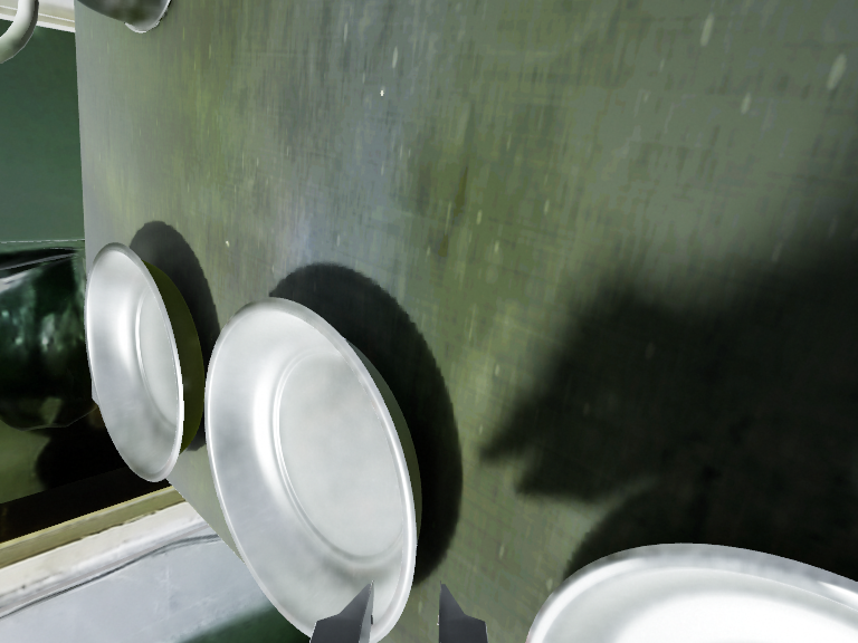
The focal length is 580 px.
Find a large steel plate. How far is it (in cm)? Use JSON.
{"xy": [301, 535], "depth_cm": 32.2}
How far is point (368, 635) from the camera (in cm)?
17.1
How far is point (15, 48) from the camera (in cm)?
55.0
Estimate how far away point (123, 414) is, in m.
0.452
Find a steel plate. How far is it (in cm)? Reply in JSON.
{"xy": [140, 399], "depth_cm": 45.8}
